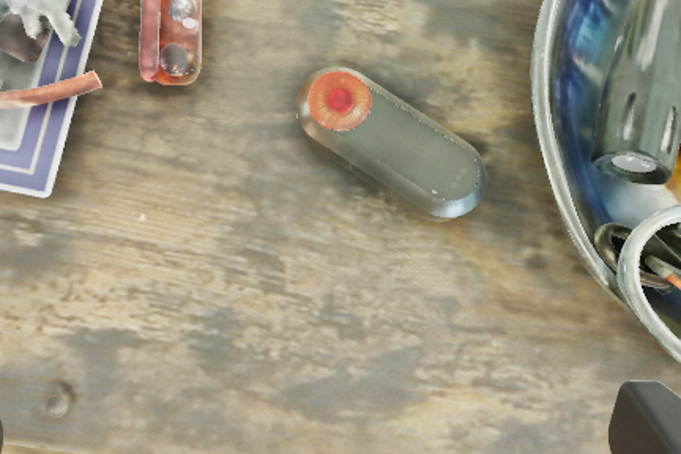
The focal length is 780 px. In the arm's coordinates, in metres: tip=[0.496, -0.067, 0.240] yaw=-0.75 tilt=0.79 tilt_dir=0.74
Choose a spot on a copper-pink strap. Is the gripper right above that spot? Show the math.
Copper-pink strap: pixel (54, 92)
Where the gripper would land: (258, 415)
Offset right in the picture ~ -0.089 m
Offset up in the picture ~ 0.133 m
Picture right, in the arm's axes = (cos(yaw), sin(yaw)) = (cos(-0.75), sin(-0.75)) = (0.732, -0.682)
Picture up, in the arm's axes = (-sin(yaw), cos(yaw)) = (0.682, 0.732)
Move = offset right * picture right + offset up * picture up = -0.089 * (0.732, -0.682) + 0.133 * (0.682, 0.732) = (0.026, 0.158) m
Target = tip + move = (0.496, -0.067) + (0.026, 0.158) = (0.522, 0.091) m
Distance to move = sqrt(0.026**2 + 0.158**2) = 0.160 m
Lined up (within 0.02 m)? 0.160 >= 0.02, so no
